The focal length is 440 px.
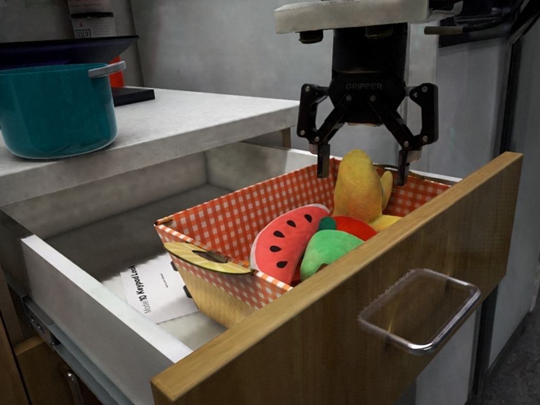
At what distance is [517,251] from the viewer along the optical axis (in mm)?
1114

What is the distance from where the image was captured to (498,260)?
499mm

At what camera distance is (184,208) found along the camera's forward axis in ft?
2.391

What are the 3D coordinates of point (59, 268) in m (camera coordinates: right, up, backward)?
(-0.173, -0.054, -0.364)

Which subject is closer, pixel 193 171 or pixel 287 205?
pixel 287 205

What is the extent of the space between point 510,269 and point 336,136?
660 millimetres

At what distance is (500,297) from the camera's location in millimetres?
1088

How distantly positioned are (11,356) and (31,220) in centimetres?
22.9

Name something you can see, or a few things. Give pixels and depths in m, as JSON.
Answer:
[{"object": "teal pot", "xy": [46, 98], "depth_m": 0.398}]

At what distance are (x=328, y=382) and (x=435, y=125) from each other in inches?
10.97

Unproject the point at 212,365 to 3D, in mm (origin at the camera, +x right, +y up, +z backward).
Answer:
(-26, -75, -205)

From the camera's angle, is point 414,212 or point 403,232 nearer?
point 403,232

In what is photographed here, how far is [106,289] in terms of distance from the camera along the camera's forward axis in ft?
1.080

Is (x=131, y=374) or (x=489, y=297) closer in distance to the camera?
(x=131, y=374)

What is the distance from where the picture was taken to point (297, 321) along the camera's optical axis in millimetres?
240

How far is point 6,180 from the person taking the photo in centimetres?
39.5

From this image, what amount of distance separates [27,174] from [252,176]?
15.34 inches

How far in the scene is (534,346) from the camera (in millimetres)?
1407
